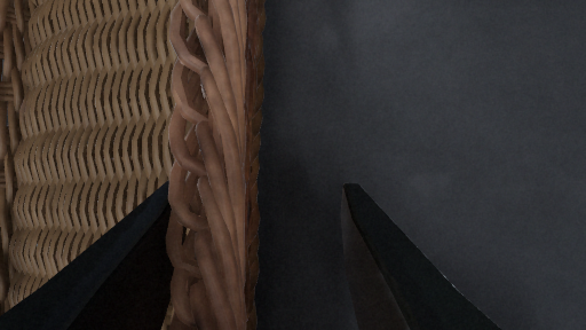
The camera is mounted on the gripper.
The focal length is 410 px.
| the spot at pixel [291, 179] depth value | 139 mm. |
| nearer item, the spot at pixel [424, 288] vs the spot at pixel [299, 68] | The spot at pixel [424, 288]. |
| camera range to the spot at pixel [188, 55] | 80 mm. |
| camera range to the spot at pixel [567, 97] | 103 mm. |
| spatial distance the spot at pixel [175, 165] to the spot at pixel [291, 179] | 62 mm. |
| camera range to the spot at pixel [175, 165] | 82 mm. |
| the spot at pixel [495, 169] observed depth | 109 mm. |
